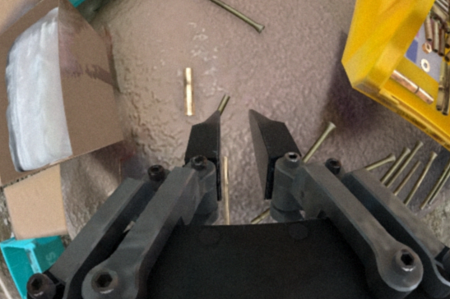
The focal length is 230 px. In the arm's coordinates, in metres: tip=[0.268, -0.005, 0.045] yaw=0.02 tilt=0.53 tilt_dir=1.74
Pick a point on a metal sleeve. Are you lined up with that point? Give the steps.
Metal sleeve: at (436, 42)
Going straight down, the gripper lands at: (236, 120)
Gap right in the picture ≈ 0.206 m
Gap up in the picture ≈ 0.075 m
Picture right, in the arm's axes = (cos(yaw), sin(yaw)) = (cos(0.02), sin(0.02)) = (1.000, 0.020)
Picture up, in the arm's axes = (-sin(yaw), cos(yaw)) = (-0.020, 1.000)
Move = gap right × picture right + gap up × picture up = 0.206 × (1.000, 0.020) + 0.075 × (-0.020, 1.000) = (0.204, 0.079) m
Target = tip + move = (0.268, -0.005) + (0.204, 0.079) = (0.472, 0.074) m
Length of the move = √(0.204² + 0.079²) = 0.219 m
Lined up (within 0.02 m)? 0.219 ≥ 0.02, so no
